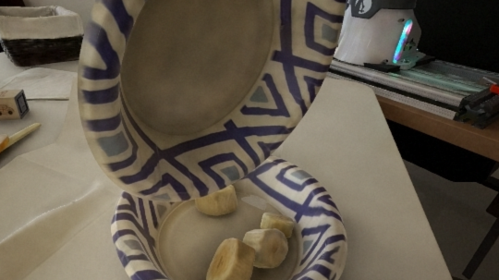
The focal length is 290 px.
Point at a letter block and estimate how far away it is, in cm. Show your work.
Position in the image: (5, 102)
Endpoints: (7, 89), (8, 120)
Size in pixels = √((8 - 7)² + (120 - 89)²) = 31 px
Physical size ≈ 3.9 cm
Depth = focal length · physical size / size in pixels = 290 · 3.9 / 31 = 36.5 cm
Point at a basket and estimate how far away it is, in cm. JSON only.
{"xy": [33, 46], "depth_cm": 54.2}
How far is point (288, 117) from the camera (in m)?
0.193
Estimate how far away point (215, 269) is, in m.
0.174
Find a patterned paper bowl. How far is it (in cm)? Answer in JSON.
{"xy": [157, 86], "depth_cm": 15.1}
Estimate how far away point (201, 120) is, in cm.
18.7
